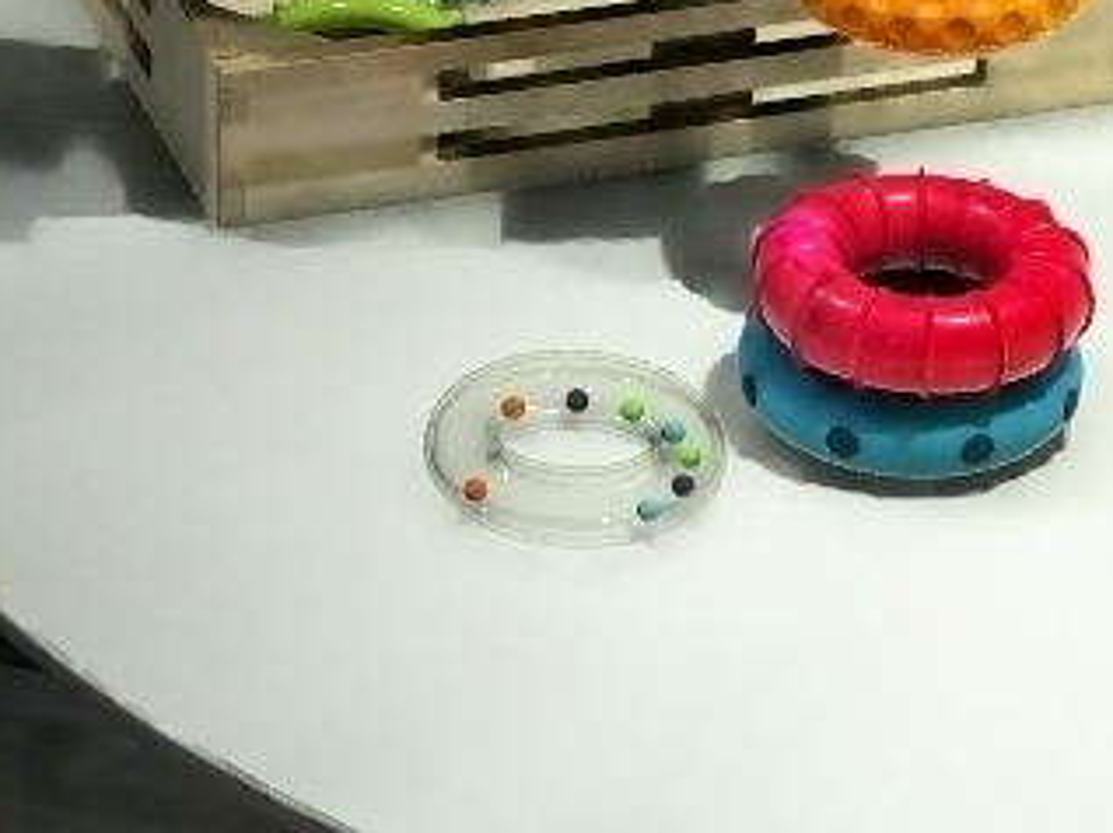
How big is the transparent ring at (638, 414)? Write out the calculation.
True size: about 8.3 cm
Opposite edges: (424, 449), (727, 449)
Size in pixels = 727 - 424 = 303 px
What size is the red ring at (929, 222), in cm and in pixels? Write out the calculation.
True size: about 9.4 cm
Opposite edges: (756, 283), (1091, 283)
Size in pixels = 1091 - 756 = 335 px
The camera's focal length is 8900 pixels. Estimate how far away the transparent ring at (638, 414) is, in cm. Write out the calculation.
Distance = focal length * true size / size in pixels = 8900 * 8.3 / 303 = 243.8 cm
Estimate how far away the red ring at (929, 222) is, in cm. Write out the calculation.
Distance = focal length * true size / size in pixels = 8900 * 9.4 / 335 = 249.7 cm
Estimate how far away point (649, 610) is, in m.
2.415
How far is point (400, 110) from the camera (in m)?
2.580
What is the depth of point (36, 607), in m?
2.398
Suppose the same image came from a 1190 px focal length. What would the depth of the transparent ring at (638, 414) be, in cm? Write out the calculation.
Distance = focal length * true size / size in pixels = 1190 * 8.3 / 303 = 32.6 cm
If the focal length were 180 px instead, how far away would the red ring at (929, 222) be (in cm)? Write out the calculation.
Distance = focal length * true size / size in pixels = 180 * 9.4 / 335 = 5.1 cm
